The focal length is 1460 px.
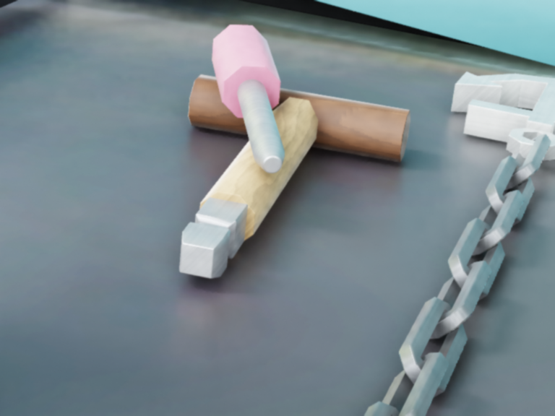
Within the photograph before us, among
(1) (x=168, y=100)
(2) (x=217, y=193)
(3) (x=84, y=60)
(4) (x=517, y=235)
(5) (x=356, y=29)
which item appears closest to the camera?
(2) (x=217, y=193)

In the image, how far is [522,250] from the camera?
0.377 metres

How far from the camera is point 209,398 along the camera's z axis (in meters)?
0.293

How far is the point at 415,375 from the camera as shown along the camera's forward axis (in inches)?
11.71

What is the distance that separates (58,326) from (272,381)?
0.049m

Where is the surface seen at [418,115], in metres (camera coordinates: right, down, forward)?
(0.045, -0.030, 0.469)

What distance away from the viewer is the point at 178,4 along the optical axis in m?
0.563

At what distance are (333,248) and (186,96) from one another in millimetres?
115

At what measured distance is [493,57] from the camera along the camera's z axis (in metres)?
0.540

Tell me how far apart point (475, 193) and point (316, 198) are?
0.048 meters

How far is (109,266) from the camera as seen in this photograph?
1.130 ft

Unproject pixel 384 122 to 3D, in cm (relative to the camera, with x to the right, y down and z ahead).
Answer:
(3.1, -2.5, 42.1)

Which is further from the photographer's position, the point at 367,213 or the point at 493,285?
the point at 367,213

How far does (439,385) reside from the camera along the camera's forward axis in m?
0.290

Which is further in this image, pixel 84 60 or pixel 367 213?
pixel 84 60

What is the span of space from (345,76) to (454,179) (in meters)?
0.093

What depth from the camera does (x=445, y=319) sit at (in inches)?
12.55
